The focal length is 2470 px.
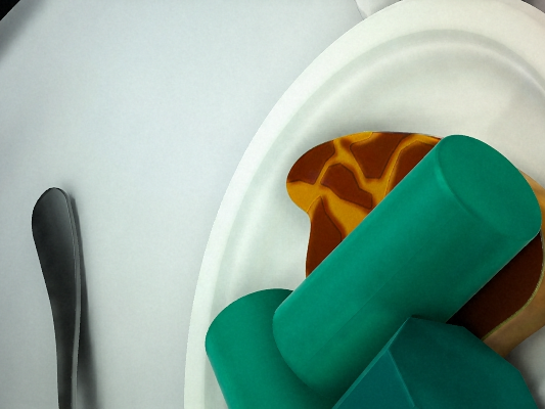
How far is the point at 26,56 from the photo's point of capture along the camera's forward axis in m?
0.75

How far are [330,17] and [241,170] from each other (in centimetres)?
4.9

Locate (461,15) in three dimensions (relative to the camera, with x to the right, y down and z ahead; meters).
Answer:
(0.043, -0.043, 0.556)

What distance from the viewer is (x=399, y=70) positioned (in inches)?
22.82

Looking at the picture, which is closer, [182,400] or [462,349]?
[462,349]

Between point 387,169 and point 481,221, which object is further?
point 387,169

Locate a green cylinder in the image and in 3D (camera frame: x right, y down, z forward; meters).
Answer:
(403,237), at (0.027, 0.007, 0.514)

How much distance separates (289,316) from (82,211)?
0.18 m

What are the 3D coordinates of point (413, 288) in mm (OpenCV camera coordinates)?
(30, 18, 517)

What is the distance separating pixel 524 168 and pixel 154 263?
0.15m

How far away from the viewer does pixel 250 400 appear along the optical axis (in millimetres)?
563

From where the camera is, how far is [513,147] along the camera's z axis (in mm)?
554

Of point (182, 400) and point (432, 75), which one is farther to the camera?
point (182, 400)

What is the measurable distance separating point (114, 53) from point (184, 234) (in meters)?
0.08

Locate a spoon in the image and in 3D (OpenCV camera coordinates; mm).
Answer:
(65, 280), at (-58, 21, 695)

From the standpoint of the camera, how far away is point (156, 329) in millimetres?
658

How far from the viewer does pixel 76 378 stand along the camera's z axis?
672 millimetres

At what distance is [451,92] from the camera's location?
0.57m

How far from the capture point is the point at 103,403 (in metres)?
0.67
